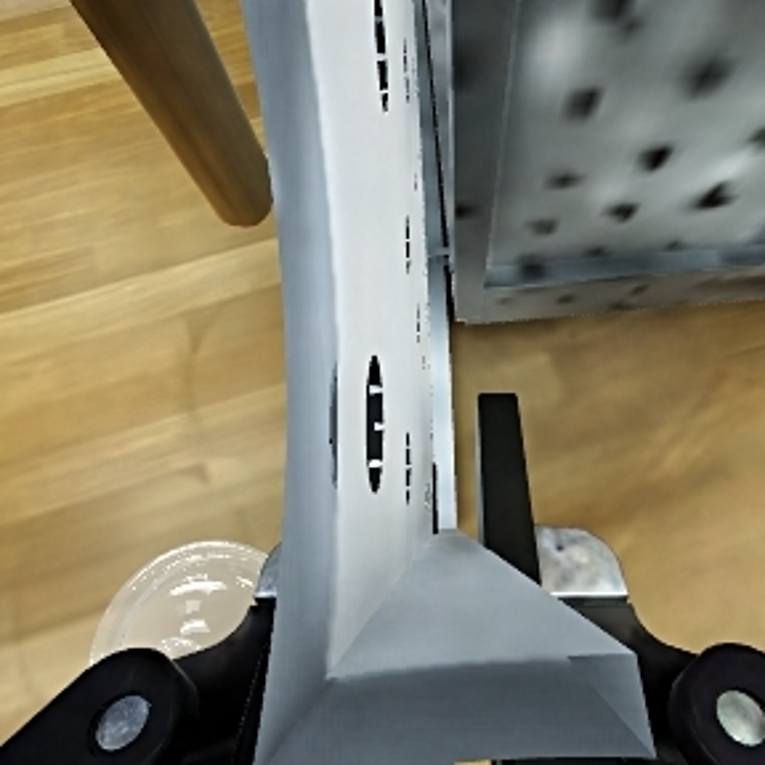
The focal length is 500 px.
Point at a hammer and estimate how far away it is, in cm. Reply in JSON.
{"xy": [136, 41], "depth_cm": 11.8}
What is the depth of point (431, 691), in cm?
2.0
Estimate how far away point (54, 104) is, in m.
0.30
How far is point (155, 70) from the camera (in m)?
0.13
